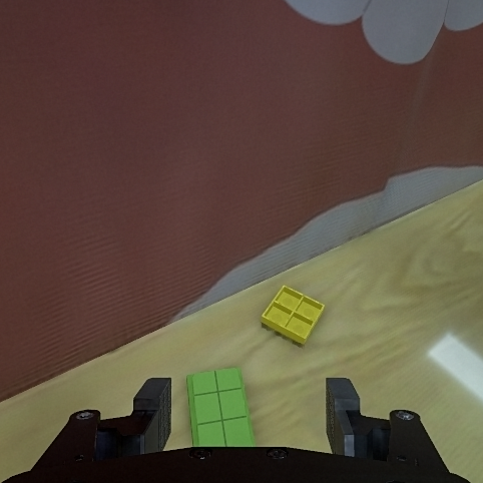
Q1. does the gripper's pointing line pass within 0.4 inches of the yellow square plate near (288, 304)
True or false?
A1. False

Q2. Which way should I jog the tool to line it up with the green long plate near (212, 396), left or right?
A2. Left

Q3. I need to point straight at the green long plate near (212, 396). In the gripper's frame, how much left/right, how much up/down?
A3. Left by 0.9 inches / down by 1.4 inches

